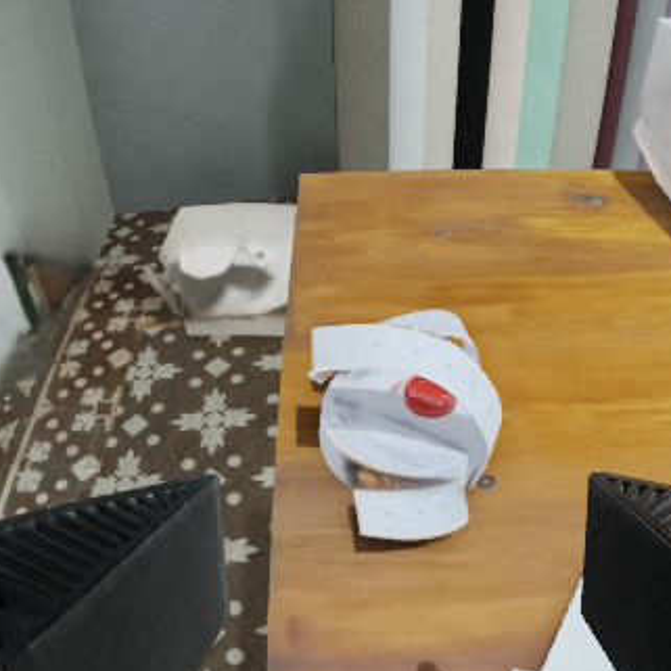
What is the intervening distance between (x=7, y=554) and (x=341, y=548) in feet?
0.566

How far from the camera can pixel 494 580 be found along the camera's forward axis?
8.23 inches

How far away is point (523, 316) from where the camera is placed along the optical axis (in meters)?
0.314

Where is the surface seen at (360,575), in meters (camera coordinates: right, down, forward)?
(0.008, 0.086, 0.215)

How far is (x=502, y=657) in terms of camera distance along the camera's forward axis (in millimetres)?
187

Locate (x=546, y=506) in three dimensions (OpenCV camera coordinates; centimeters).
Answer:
(8.0, 6.7, 23.0)

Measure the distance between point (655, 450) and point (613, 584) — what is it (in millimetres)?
188

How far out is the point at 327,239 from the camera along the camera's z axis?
37.6 cm

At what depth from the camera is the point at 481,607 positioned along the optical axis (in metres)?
0.202

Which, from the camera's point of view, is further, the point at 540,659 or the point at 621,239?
the point at 621,239

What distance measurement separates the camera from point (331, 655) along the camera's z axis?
0.193m

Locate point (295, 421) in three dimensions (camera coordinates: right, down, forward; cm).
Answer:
(-1.7, 3.7, 27.2)

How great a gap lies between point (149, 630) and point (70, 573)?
14mm

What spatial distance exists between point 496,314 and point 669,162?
0.163m

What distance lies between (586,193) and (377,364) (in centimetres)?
27.2

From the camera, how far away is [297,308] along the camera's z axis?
0.328 metres

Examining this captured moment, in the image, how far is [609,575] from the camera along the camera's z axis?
84mm

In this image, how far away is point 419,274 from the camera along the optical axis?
1.131ft

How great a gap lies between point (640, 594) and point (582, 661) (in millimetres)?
135
